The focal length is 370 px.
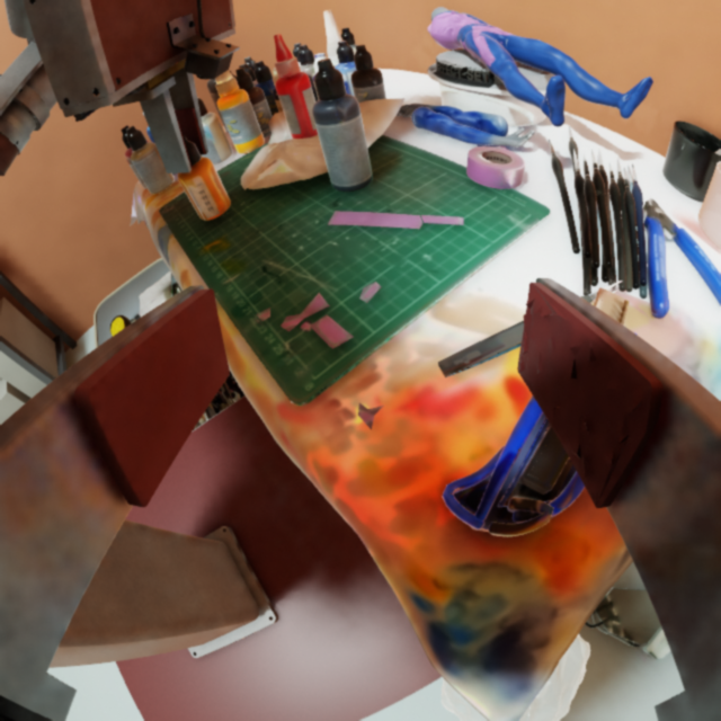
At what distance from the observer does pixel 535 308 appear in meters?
0.067

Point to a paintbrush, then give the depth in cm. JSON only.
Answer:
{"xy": [606, 239], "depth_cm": 19.0}

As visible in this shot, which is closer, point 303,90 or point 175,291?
point 303,90

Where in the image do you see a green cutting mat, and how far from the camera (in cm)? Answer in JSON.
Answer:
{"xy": [283, 273], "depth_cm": 23.0}

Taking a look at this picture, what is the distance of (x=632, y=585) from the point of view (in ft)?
1.898

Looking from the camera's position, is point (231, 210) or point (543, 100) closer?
point (543, 100)

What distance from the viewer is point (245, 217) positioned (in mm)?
275

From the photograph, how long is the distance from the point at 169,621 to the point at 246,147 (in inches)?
19.88

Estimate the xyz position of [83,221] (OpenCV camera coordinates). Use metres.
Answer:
(-1.078, -0.542, 1.080)

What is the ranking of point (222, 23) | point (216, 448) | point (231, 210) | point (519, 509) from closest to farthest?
point (519, 509), point (222, 23), point (231, 210), point (216, 448)

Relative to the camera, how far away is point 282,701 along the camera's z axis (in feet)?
1.227

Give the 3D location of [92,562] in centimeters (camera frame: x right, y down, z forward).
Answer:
(-3.6, 2.7, 3.5)

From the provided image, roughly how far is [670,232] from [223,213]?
358mm

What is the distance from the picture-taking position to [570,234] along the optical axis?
20.8 centimetres

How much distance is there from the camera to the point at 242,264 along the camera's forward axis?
24.3 cm

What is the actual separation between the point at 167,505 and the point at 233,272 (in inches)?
20.92

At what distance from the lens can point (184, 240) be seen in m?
0.278

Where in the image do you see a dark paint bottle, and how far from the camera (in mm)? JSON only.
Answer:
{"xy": [370, 90], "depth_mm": 305}

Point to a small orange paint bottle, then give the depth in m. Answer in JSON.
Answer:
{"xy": [211, 206], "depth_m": 0.266}

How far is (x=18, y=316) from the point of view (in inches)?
38.85

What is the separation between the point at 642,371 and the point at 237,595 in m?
0.550
